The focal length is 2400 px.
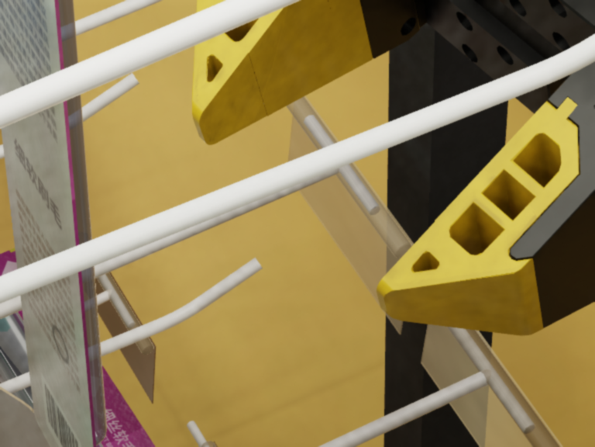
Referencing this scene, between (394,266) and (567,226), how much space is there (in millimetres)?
44

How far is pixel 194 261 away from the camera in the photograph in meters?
2.145

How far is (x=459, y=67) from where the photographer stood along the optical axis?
110.8cm

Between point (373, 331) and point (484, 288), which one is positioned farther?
point (373, 331)

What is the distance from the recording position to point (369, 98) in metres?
2.273

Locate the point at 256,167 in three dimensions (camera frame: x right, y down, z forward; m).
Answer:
(-0.038, -0.052, 2.218)

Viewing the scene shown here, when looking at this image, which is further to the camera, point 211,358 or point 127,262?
point 211,358

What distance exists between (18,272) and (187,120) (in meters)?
1.859

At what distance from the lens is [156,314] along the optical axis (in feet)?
6.910

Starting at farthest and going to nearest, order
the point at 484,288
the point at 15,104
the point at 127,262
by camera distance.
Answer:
the point at 127,262 → the point at 484,288 → the point at 15,104

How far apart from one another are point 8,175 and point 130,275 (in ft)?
5.122

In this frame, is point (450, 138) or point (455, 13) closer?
point (455, 13)

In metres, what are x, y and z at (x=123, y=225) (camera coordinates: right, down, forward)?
(-0.158, 0.002, 2.175)

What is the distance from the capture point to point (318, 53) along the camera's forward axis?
2.090 feet

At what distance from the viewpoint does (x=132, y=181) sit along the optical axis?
221.0 cm

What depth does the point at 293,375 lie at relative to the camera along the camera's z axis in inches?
81.10

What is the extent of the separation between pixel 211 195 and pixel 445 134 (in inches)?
28.75

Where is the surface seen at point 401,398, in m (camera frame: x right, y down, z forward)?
(0.058, 0.096, 1.323)

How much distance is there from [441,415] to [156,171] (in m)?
0.943

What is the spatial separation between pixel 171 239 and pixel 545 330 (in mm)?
1354

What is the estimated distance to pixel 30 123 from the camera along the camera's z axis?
1.767 ft

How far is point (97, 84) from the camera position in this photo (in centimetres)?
38.5

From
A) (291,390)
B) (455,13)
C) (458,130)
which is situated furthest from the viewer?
(291,390)
